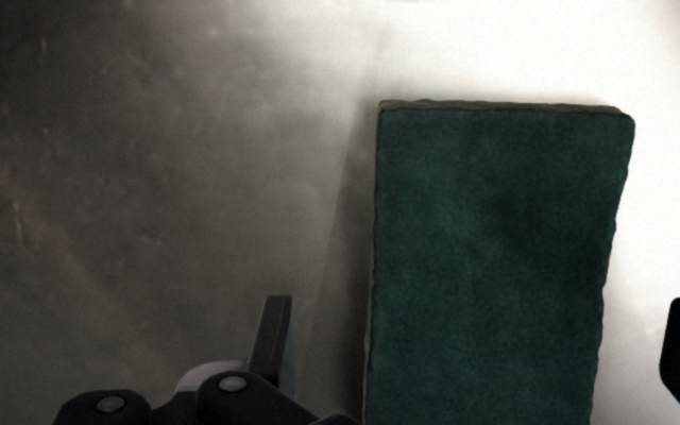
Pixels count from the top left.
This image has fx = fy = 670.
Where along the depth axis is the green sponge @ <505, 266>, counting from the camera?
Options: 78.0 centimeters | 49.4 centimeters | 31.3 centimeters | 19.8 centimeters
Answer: 19.8 centimeters
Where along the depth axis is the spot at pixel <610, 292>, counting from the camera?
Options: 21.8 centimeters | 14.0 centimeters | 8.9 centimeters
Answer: 21.8 centimeters
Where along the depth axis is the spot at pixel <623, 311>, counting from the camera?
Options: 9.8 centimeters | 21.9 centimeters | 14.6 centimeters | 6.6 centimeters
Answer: 21.9 centimeters
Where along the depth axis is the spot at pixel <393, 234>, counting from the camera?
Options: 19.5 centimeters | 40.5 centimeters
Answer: 19.5 centimeters
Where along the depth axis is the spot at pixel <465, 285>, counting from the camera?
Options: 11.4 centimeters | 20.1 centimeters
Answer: 20.1 centimeters
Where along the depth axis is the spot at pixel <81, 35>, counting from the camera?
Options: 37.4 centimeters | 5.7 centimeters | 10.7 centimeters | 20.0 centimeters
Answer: 20.0 centimeters
